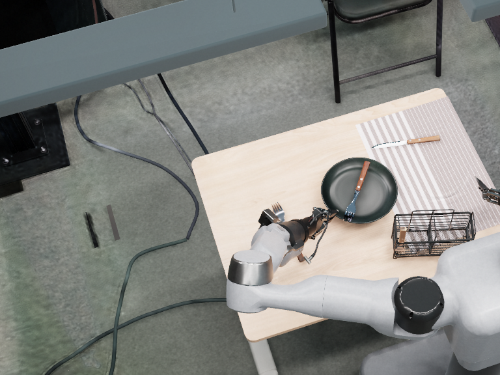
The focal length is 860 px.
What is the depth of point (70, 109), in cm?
337.9
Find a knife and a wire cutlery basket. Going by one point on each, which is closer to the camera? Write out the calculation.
Knife: pixel (388, 145), depth ≈ 252.8 cm
Wire cutlery basket: pixel (467, 238), depth ≈ 222.9 cm
Compare the depths: 222.9 < 252.8
Closer: wire cutlery basket
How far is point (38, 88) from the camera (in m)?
0.813
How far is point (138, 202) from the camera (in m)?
3.157
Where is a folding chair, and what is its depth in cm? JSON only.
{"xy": [357, 15], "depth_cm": 302.2}
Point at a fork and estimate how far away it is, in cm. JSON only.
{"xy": [359, 185], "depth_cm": 238.7}
